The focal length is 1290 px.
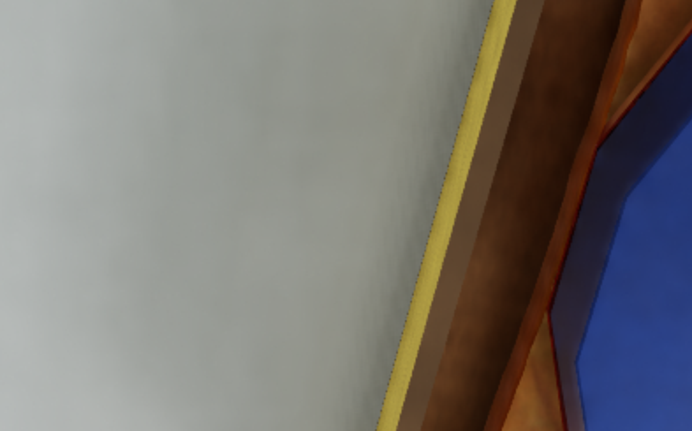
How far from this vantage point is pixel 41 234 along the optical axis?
19.8 cm

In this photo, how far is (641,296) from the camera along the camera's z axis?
147 mm

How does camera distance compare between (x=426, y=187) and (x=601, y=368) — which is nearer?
(x=601, y=368)

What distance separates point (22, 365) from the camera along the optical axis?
206 mm

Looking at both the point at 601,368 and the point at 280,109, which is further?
the point at 280,109

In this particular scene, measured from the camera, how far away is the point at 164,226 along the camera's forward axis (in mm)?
195

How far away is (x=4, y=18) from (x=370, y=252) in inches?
2.45

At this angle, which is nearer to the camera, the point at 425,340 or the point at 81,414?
the point at 425,340

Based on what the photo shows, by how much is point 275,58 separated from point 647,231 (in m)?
0.064

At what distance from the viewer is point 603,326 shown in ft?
0.488

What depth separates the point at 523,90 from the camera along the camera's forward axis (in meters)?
0.178

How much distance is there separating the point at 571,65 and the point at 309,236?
4.7cm

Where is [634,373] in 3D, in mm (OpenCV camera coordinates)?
(34, 19, 150)

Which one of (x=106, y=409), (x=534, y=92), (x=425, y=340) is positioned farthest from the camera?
(x=106, y=409)

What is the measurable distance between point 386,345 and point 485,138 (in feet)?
0.263

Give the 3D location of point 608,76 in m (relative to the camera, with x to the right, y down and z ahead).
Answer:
(0.035, -0.019, 0.170)

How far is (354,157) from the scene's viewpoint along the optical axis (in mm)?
188

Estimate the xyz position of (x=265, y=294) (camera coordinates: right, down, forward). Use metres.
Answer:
(-0.012, 0.012, 0.197)

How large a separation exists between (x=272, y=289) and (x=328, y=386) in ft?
0.060

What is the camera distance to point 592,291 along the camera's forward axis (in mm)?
149

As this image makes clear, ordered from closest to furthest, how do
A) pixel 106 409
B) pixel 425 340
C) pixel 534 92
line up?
pixel 425 340 → pixel 534 92 → pixel 106 409

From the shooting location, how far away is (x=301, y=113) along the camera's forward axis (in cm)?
18.6
